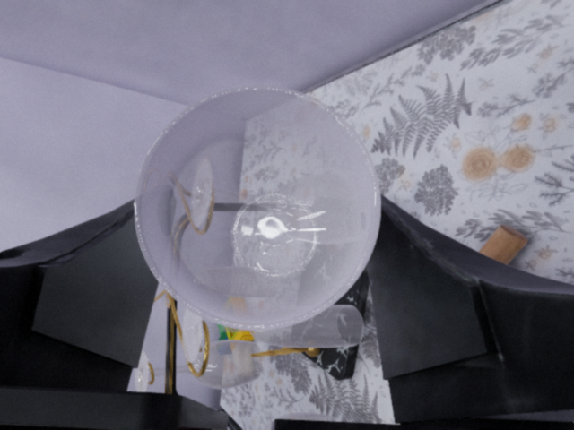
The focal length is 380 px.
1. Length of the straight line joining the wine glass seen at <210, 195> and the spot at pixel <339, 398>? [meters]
0.512 m
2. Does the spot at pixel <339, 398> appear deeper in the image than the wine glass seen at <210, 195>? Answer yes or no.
Yes
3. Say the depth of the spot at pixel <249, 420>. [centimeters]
78.7 cm
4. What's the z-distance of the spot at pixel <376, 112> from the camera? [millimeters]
582 mm
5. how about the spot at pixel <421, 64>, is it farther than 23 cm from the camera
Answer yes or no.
Yes
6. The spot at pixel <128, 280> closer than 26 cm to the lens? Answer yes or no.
Yes
